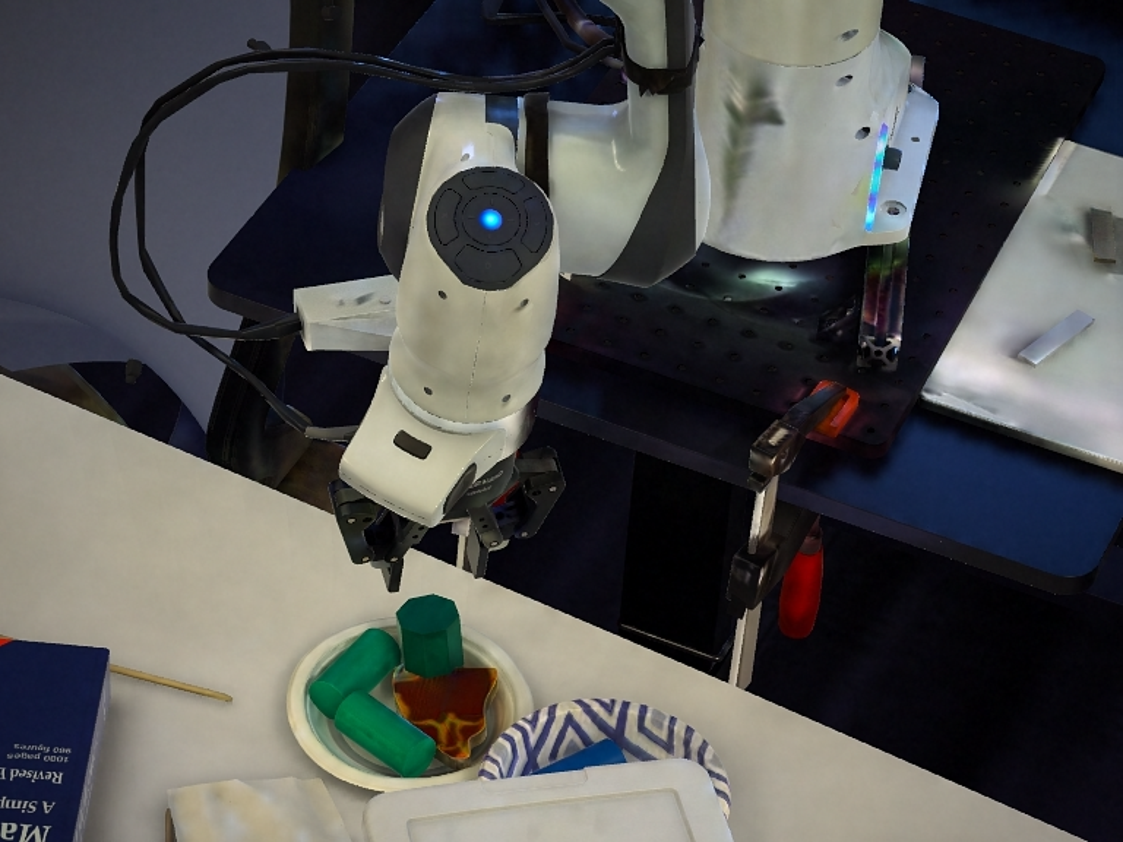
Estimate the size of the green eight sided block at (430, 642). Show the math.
Physical span: about 5.2 cm
Endpoints: (425, 594), (434, 676)
Span in the image = sqrt((434 - 425)^2 + (676 - 594)^2) = 82 px
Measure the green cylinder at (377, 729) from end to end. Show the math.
Physical span: about 6.6 cm
Endpoints: (340, 703), (428, 765)
Span in the image = sqrt((428 - 340)^2 + (765 - 703)^2) = 108 px
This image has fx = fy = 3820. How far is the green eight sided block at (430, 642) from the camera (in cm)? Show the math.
Distance from the camera = focal length * physical span / span in the image = 3820 * 5.2 / 82 = 242.2 cm
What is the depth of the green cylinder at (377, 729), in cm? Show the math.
Distance from the camera = focal length * physical span / span in the image = 3820 * 6.6 / 108 = 233.4 cm
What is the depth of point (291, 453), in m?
2.728
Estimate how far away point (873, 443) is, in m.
2.350
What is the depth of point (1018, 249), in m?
2.507
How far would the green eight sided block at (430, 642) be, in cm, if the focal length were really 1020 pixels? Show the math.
Distance from the camera = focal length * physical span / span in the image = 1020 * 5.2 / 82 = 64.7 cm
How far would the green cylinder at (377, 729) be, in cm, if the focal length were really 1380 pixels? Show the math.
Distance from the camera = focal length * physical span / span in the image = 1380 * 6.6 / 108 = 84.3 cm
